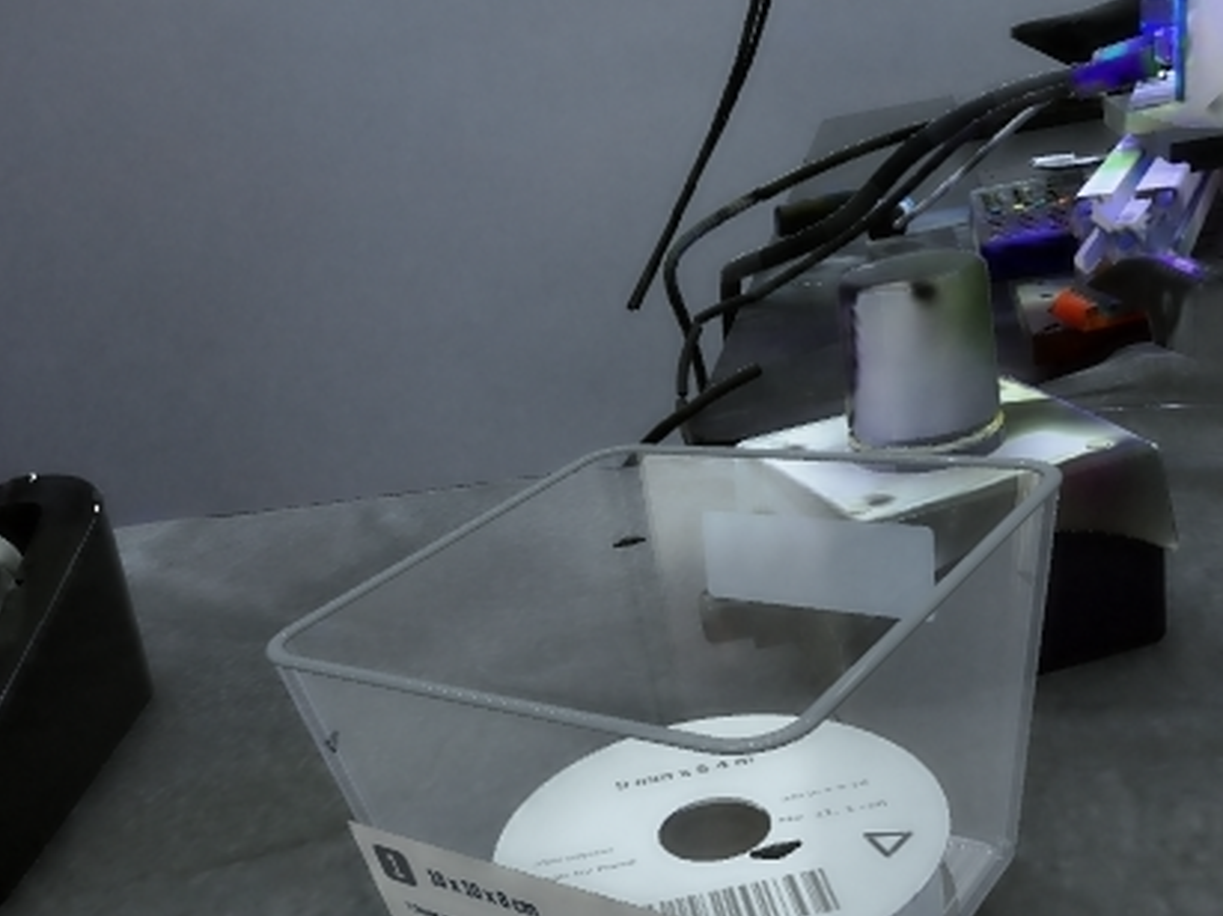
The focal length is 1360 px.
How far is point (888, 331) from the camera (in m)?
0.308
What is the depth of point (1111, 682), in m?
0.311
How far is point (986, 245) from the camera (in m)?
0.621
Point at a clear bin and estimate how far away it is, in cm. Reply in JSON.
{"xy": [537, 694], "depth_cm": 26.9}
